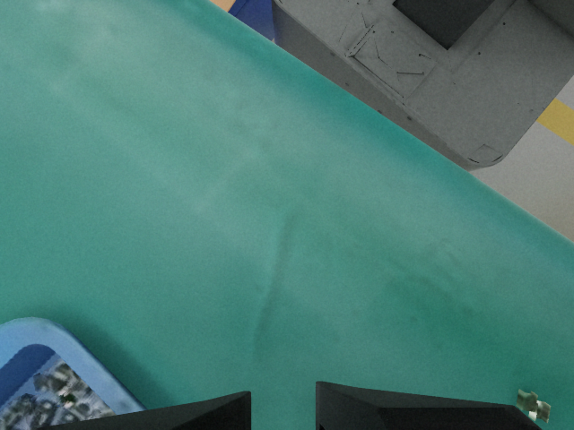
Estimate the camera's range to point (x=484, y=132). 0.636 m
Estimate depth: point (x=513, y=90). 0.637 m
Say the depth of point (x=314, y=40). 0.657 m
Distance of point (x=426, y=28) from camera < 0.5 m? no
Tell me how far into the scene point (x=430, y=64) sits, measured from the camera. 0.638 m
depth of point (x=387, y=84) 0.639 m
